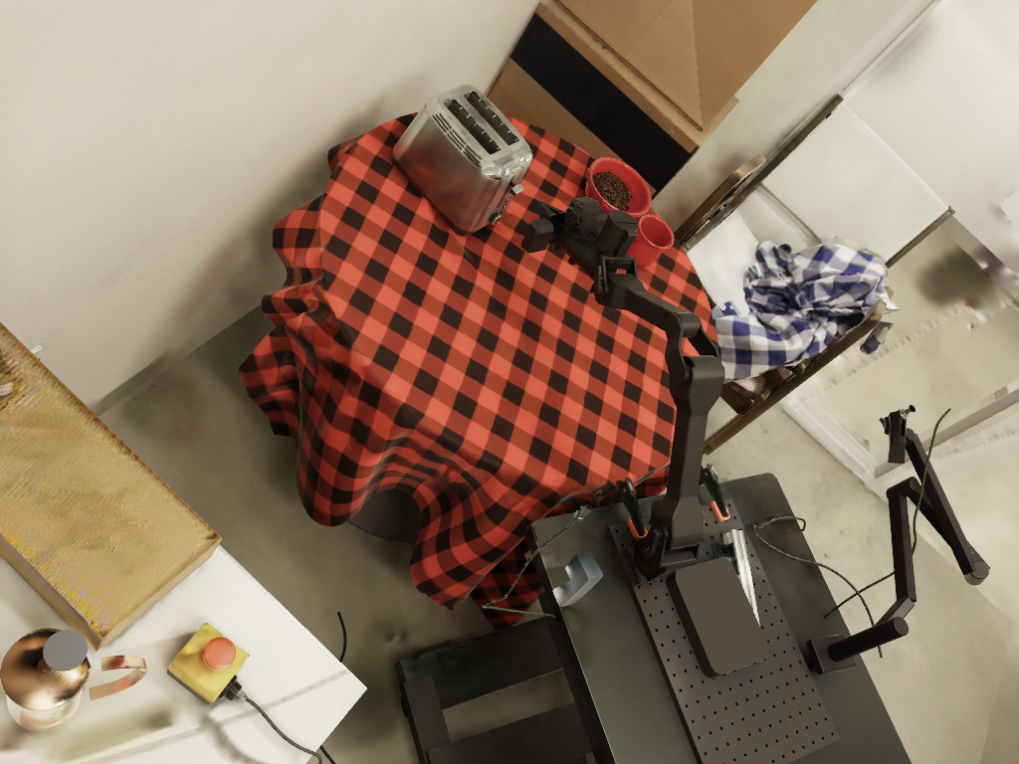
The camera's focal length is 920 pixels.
Planning a pinch grasp on the silver toaster: how wide is it?
Answer:
0.26 meters.
At what distance from the camera does the coffee press lid at column 48, row 663 appear?
Answer:
0.98 meters.
Which is farther away in this picture, the cylindrical container at column 57, row 718 or the chair at column 901, row 211?
Answer:
The chair.
